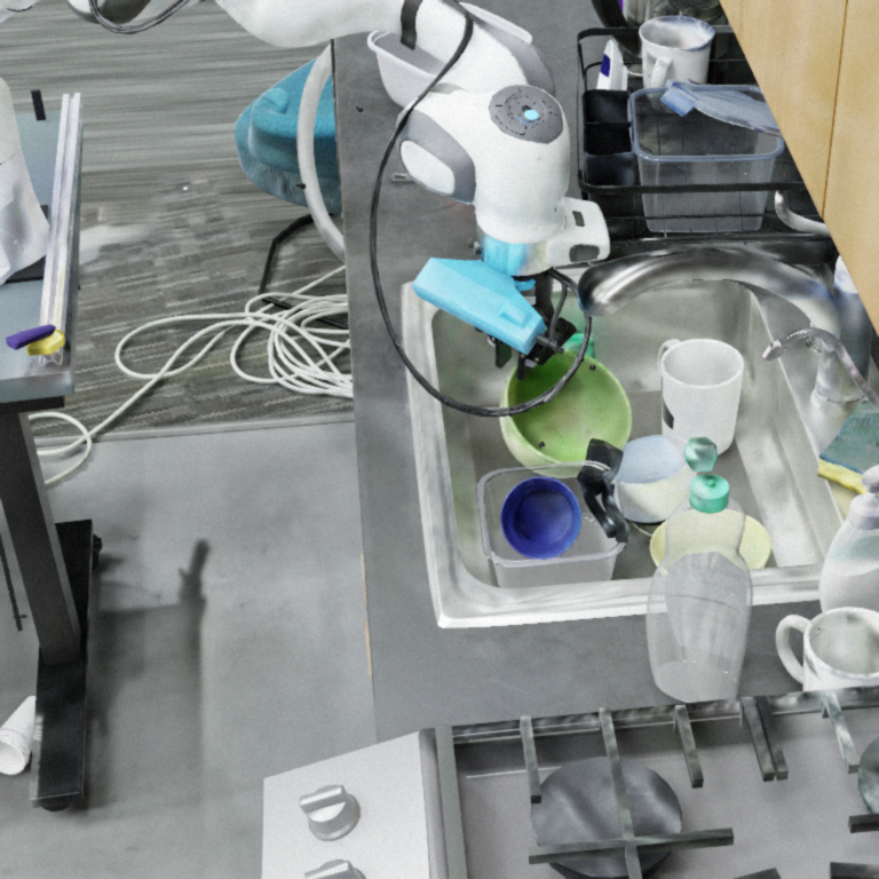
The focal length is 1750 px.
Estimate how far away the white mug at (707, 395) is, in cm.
188.3
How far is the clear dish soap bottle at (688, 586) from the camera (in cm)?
142.4
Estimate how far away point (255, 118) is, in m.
3.016
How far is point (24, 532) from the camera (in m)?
2.471
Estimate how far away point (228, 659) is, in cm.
273.5
